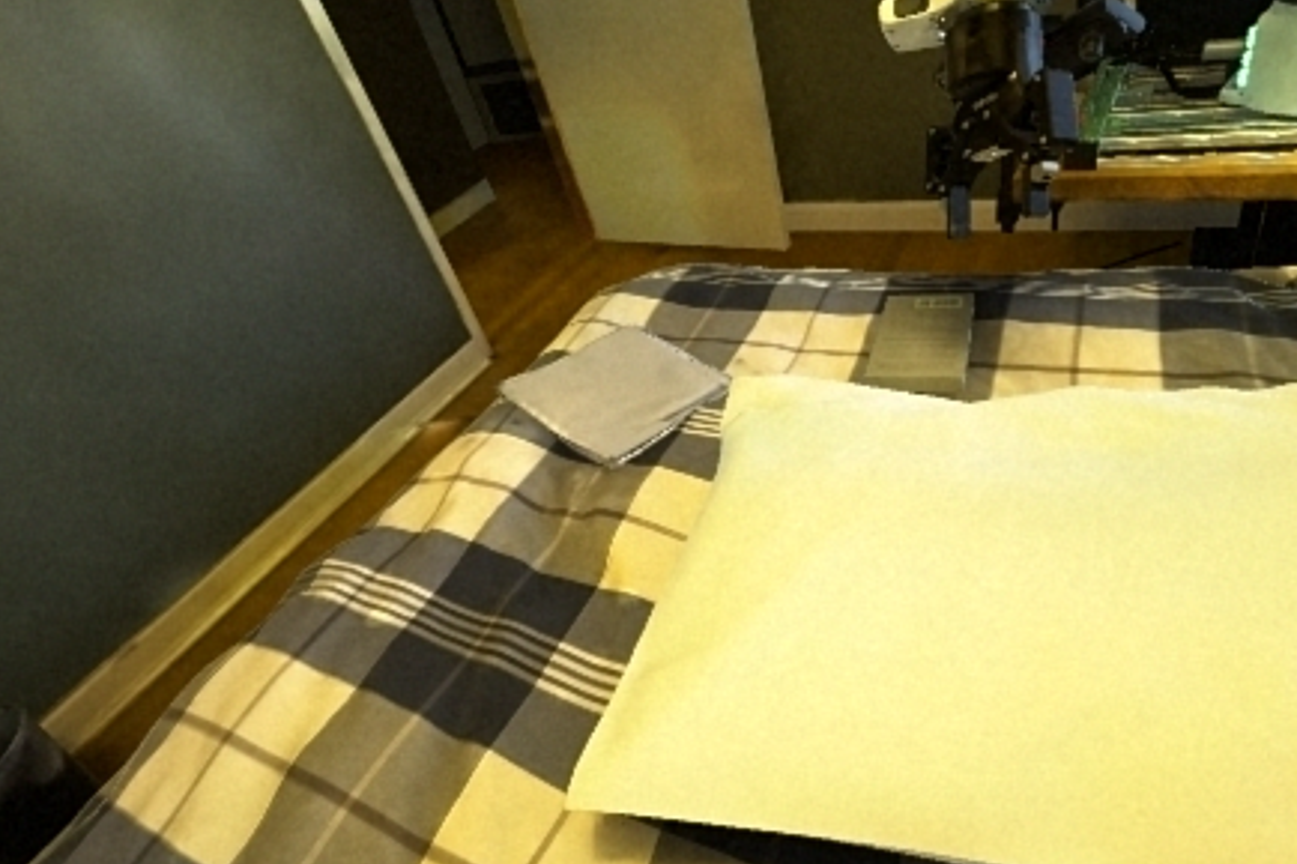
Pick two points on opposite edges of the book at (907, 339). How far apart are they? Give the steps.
Physical size ≈ 10.4 cm
Edge pixels: (876, 336), (967, 346)
Apparent size = √((967 - 876)² + (346 - 336)²) = 92 px
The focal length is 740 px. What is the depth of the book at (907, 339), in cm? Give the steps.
Distance from the camera = focal length · physical size / apparent size = 740 · 10.4 / 92 = 83.7 cm
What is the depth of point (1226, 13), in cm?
100.5
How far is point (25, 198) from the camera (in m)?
1.391
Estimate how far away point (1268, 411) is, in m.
0.581
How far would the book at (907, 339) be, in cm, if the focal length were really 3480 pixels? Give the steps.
Distance from the camera = focal length · physical size / apparent size = 3480 · 10.4 / 92 = 393.4 cm
